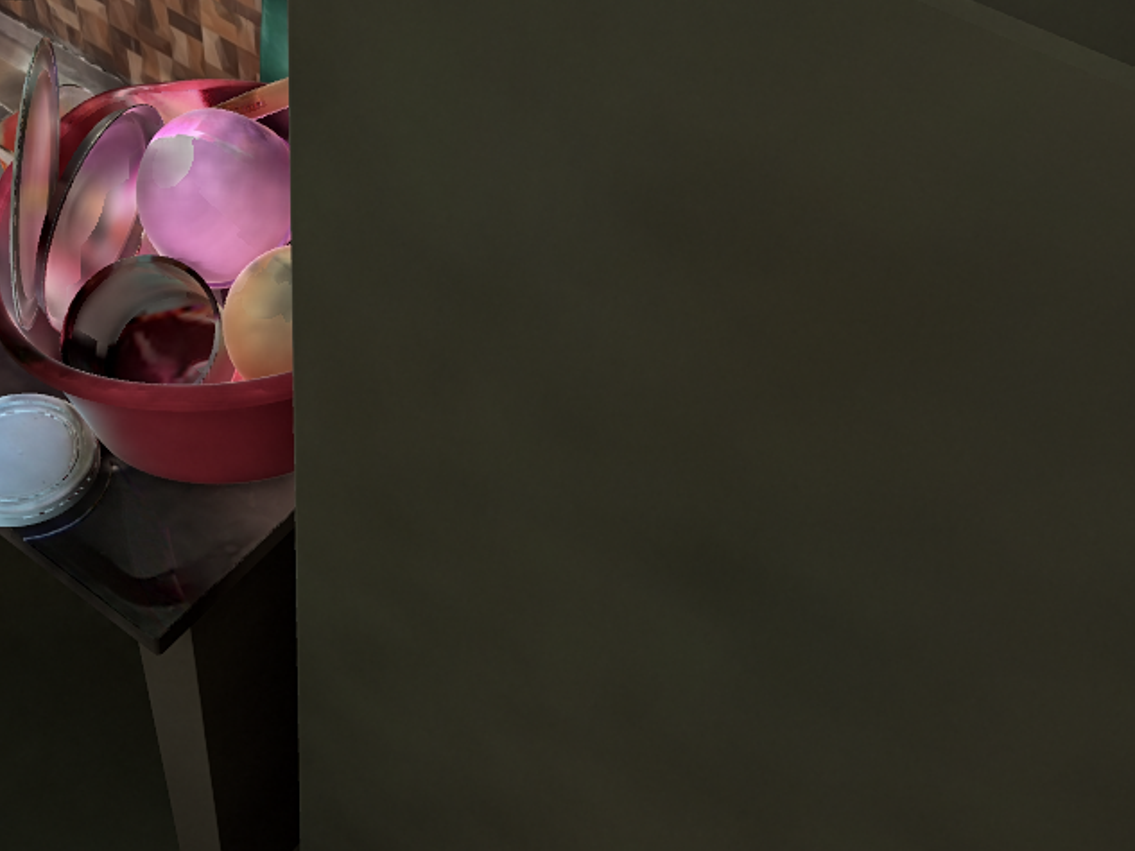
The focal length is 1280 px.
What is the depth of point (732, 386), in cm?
68.9
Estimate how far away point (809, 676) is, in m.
0.80
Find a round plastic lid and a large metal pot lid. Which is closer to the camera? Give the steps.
Round plastic lid: at (49, 457), depth ≈ 128.5 cm
Large metal pot lid: at (31, 137), depth ≈ 115.1 cm
Depths: 115.1 < 128.5
Closer to the camera: large metal pot lid
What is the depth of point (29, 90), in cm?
111.1
